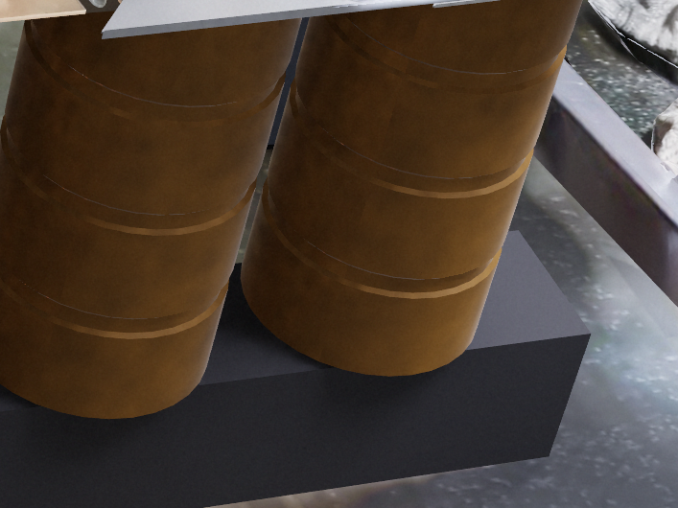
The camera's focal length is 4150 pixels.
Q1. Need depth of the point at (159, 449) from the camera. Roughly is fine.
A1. Around 2.9 metres

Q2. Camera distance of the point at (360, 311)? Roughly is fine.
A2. Around 2.9 metres

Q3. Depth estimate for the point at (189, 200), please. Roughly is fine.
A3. Around 2.7 metres

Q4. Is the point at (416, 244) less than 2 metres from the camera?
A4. No

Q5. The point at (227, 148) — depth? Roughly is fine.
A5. Around 2.7 metres

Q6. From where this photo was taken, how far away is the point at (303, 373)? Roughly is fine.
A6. Around 2.9 metres

